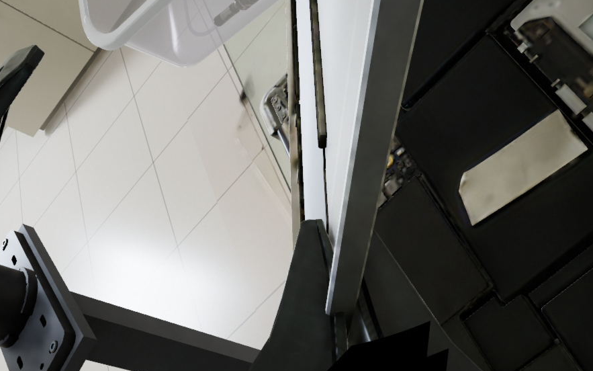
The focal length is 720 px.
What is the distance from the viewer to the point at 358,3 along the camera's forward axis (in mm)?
82

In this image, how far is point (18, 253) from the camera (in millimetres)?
643

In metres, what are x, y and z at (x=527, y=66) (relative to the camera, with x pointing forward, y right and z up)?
(0.323, 0.101, 0.052)

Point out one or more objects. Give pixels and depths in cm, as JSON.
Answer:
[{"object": "beige strip", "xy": [520, 161], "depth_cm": 30.0}]

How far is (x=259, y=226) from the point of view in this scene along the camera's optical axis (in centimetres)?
183.9

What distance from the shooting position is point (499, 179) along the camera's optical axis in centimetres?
30.3

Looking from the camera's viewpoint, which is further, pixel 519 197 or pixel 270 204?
pixel 270 204

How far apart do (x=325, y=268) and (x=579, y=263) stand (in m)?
0.199

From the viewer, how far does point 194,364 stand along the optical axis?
70.4cm

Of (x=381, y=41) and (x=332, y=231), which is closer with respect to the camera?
(x=381, y=41)

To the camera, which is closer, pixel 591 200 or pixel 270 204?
pixel 591 200

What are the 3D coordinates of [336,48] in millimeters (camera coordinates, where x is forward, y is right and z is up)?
(107, 6, 20)

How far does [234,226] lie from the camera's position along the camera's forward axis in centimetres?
191.4

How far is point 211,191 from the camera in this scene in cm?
205.4

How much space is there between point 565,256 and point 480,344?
4.6cm

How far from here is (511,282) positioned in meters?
0.283

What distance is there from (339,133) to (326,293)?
0.023 meters
